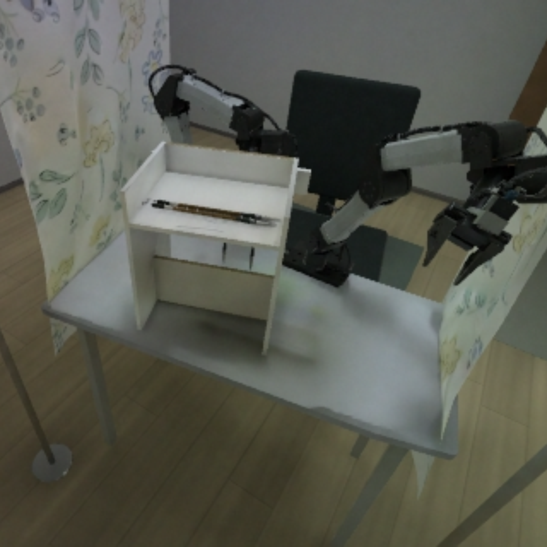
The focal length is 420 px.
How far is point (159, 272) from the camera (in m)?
1.057
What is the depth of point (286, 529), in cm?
138.5
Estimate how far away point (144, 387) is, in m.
1.780
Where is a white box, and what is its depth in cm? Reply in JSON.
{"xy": [173, 170], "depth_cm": 100.6}
